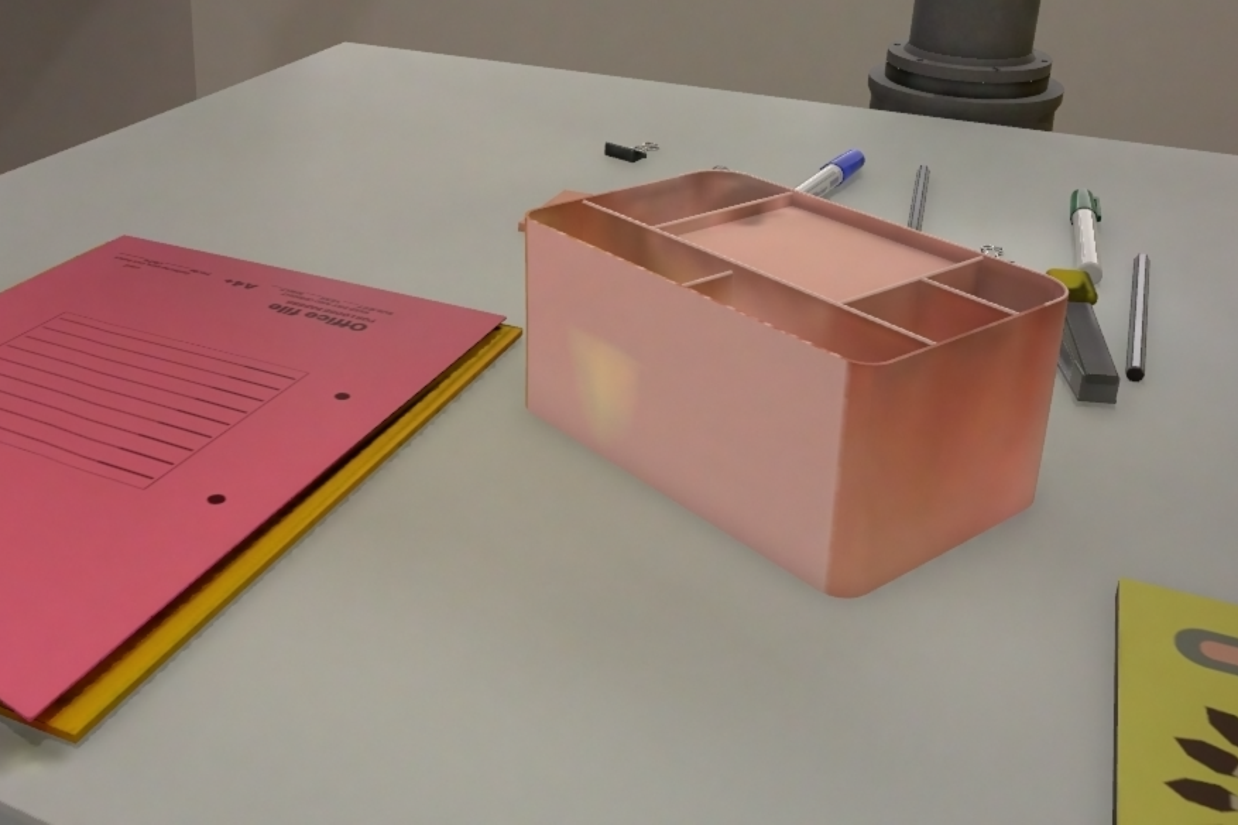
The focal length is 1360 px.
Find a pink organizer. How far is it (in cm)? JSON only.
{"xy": [802, 370], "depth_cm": 48.4}
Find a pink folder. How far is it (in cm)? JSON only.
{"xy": [28, 519], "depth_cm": 52.1}
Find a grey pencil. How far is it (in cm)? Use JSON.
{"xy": [1139, 264], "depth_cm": 79.4}
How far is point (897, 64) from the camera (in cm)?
116.6
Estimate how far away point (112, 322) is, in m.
0.693
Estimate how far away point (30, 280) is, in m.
0.744
